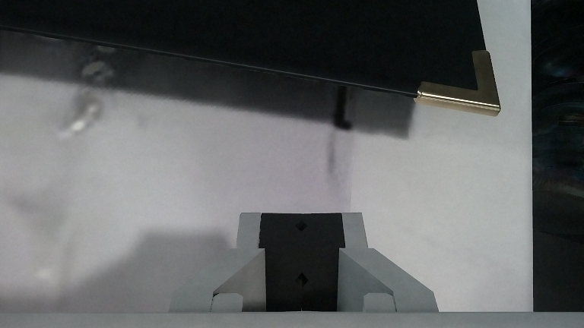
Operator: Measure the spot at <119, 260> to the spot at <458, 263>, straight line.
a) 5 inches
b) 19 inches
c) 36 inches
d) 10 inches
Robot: a) 5 inches
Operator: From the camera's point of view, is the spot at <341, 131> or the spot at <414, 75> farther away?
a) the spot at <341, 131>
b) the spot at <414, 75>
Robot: a) the spot at <341, 131>
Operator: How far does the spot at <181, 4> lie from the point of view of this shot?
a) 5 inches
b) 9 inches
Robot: b) 9 inches
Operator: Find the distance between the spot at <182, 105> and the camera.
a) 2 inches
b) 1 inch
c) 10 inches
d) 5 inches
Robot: c) 10 inches
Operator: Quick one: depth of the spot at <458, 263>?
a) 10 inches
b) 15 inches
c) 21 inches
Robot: a) 10 inches
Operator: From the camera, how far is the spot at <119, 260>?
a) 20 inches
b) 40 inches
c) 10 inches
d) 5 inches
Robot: c) 10 inches
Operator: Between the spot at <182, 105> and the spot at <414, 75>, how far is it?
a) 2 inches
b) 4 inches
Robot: b) 4 inches
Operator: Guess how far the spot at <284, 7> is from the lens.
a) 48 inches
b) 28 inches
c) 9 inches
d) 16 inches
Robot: c) 9 inches
